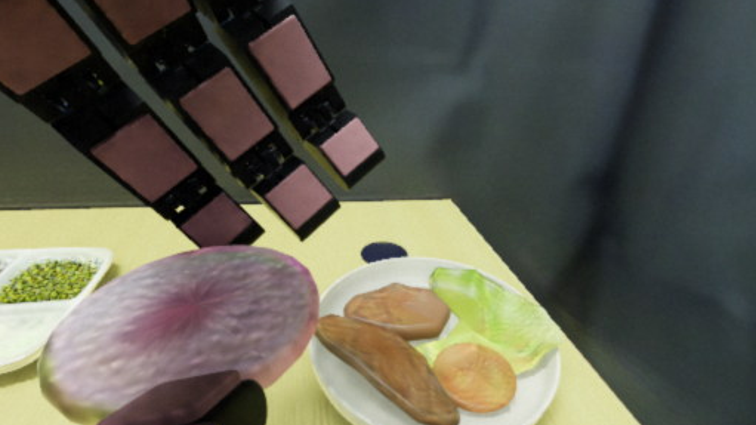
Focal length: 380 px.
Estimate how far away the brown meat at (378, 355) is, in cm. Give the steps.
Actual size ≈ 13.0 cm
Edge pixels: (328, 314), (460, 422)
Size in pixels = √((460 − 328)² + (422 − 314)²) = 171 px
Depth = focal length × actual size / size in pixels = 380 × 13.0 / 171 = 28.9 cm
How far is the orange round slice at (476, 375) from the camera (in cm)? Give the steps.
Actual size ≈ 6.7 cm
Edge pixels: (454, 343), (499, 410)
Size in pixels = √((499 − 454)² + (410 − 343)²) = 81 px
Depth = focal length × actual size / size in pixels = 380 × 6.7 / 81 = 31.4 cm
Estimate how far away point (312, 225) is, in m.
0.183
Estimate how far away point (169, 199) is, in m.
0.172
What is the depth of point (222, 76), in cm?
14.8
